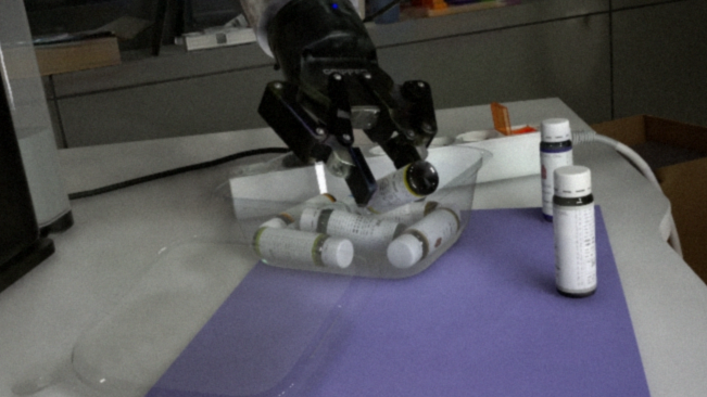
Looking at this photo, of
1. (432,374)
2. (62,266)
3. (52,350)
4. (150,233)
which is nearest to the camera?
(432,374)

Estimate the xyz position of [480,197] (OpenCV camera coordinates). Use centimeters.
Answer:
(11.2, -0.1, 69.0)

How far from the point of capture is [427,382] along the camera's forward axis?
0.40m

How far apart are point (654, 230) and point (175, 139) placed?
28.57 inches

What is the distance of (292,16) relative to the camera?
0.58 meters

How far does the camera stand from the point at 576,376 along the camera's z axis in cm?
39.1

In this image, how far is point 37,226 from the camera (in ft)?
2.22

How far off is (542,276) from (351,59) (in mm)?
215

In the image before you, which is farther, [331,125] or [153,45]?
[153,45]

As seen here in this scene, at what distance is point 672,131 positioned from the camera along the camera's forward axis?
186.8 centimetres

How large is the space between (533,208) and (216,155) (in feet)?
1.54

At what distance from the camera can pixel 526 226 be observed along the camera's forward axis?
0.60m

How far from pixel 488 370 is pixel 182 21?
1661 millimetres

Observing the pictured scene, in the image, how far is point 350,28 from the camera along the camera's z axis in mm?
574

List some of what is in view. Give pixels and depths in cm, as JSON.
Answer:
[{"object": "white bottle", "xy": [578, 253], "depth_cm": 46.2}, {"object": "black power cord", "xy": [142, 180], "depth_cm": 88.1}]

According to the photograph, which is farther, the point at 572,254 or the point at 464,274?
the point at 464,274

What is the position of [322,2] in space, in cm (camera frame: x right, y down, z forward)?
(-2.4, -14.8, 58.6)

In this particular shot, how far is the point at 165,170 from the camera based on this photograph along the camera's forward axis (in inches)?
36.65
